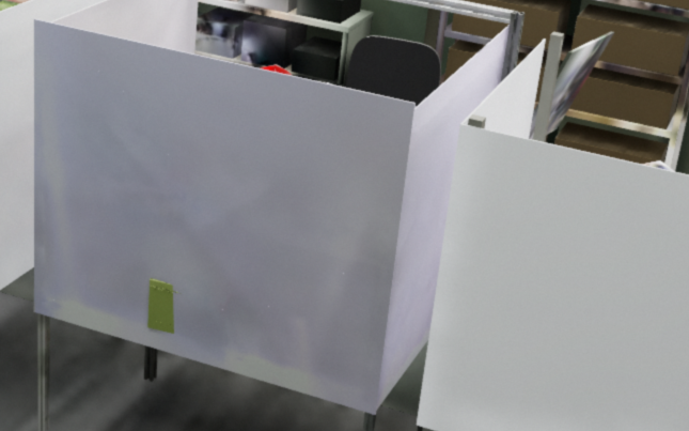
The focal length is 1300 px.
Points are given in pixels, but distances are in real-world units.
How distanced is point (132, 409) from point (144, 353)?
434 millimetres

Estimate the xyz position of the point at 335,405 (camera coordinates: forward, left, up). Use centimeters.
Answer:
(535.4, 3.5, -78.5)

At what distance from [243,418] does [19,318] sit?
1221 millimetres

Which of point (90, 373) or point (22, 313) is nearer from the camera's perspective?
point (90, 373)

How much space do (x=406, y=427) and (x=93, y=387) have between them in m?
1.288

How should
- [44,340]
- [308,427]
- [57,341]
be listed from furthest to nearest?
[57,341] > [308,427] > [44,340]

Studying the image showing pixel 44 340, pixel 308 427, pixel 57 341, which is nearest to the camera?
pixel 44 340

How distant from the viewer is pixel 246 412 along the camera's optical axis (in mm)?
5244

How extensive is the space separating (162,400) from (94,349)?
1.605 feet

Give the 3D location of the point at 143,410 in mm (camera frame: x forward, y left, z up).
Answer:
(5183, 804, -778)

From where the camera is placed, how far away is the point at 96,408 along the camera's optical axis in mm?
5164

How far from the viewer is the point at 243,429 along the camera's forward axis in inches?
202.01

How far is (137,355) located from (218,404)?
50.0 cm

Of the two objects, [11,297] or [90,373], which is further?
[11,297]

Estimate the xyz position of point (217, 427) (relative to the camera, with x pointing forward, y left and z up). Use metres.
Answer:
(5.127, 0.503, -0.837)

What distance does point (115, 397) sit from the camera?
17.214 ft

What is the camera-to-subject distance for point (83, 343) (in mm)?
5599

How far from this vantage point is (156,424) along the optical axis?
5104 mm

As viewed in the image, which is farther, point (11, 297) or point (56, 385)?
point (11, 297)

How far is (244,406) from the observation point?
207.78 inches

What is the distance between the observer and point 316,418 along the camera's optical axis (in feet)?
17.235

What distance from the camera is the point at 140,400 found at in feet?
17.204

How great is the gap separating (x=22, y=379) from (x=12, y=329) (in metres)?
0.407
